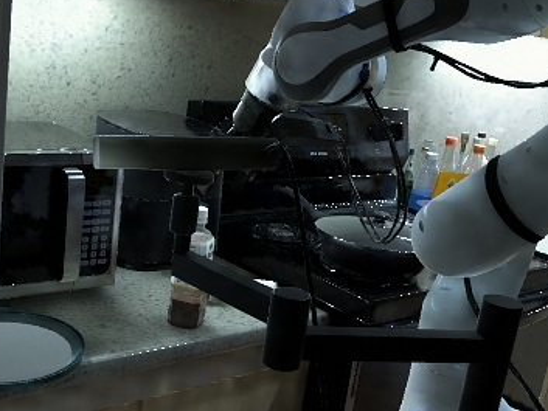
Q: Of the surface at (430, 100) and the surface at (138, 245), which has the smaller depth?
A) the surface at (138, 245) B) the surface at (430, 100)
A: A) the surface at (138, 245)
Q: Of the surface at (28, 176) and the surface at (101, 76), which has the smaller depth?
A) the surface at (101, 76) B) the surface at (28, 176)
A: B) the surface at (28, 176)
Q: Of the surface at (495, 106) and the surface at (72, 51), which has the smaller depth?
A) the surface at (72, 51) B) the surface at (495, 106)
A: A) the surface at (72, 51)
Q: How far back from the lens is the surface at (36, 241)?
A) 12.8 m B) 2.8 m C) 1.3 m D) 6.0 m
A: C) 1.3 m
